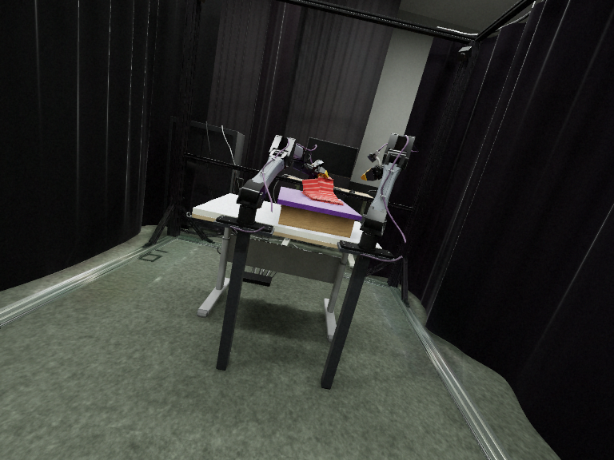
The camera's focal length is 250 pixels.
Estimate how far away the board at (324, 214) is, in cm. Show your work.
Real span ≈ 32.3 cm
Edges: (280, 205), (354, 221)
Apparent span = √((354 − 280)² + (221 − 205)²) = 76 px
Distance = focal length × real span ÷ apparent span = 250 × 32.3 ÷ 76 = 106.2 cm
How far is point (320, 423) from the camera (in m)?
0.940
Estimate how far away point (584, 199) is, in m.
1.174
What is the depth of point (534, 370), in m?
1.230
